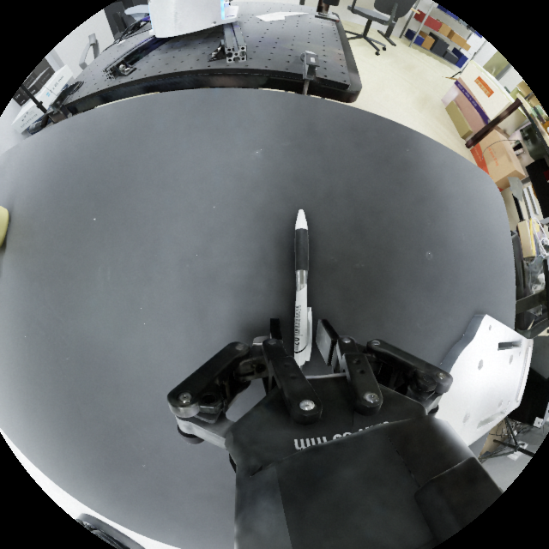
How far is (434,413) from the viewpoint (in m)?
0.076

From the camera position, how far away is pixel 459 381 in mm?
155

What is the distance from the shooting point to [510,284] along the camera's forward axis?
19.9 centimetres

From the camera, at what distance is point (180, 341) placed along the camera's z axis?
0.168 m

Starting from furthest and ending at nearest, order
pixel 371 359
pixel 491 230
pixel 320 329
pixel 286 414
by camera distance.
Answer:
pixel 491 230 → pixel 320 329 → pixel 371 359 → pixel 286 414

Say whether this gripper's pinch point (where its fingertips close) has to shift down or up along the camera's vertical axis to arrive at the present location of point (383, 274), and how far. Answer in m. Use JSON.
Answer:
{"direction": "up", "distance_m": 0.044}

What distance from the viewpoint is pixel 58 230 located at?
17.3 cm

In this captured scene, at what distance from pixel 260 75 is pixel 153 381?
16.32 inches

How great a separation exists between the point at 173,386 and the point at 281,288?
5.15 inches

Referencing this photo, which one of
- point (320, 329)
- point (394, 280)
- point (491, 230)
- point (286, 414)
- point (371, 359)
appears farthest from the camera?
point (491, 230)

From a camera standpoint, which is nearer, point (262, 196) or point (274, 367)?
point (274, 367)

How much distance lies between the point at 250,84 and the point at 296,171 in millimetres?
217

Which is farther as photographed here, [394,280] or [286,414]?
[394,280]

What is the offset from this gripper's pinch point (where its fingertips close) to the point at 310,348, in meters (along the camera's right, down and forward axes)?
(0.010, 0.016, -0.003)

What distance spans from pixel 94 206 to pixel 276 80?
30.8cm

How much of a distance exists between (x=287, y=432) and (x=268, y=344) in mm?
61

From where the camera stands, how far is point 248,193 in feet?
0.622

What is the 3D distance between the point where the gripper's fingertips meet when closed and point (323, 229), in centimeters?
9.0

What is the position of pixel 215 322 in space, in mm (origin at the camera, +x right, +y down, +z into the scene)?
(-48, 40, 172)

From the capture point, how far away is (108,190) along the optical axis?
0.602ft

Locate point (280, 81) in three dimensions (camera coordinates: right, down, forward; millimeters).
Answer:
(10, -296, 243)

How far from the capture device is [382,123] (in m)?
0.216

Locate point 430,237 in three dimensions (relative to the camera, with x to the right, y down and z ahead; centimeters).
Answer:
(17.2, -4.1, 19.5)

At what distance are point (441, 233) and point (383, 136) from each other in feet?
0.454

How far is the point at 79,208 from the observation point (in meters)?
0.179

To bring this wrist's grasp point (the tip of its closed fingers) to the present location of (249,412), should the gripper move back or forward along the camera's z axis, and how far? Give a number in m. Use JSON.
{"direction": "back", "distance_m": 0.098}
